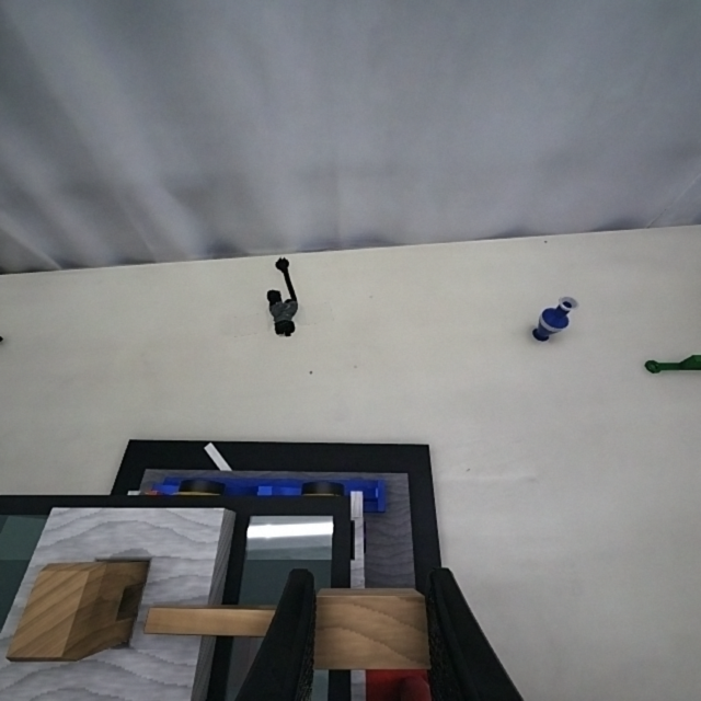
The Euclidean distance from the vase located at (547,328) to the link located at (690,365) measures 16.4 cm.
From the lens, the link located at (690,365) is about 37.9 cm away.
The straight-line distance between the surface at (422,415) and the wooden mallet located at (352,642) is 29.0 cm.
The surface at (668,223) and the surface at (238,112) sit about 63.1 cm from each other.
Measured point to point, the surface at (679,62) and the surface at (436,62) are 24.4 cm apart.
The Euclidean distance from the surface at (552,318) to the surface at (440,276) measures 14.8 cm.
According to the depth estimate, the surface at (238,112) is 33.1 cm from the camera.
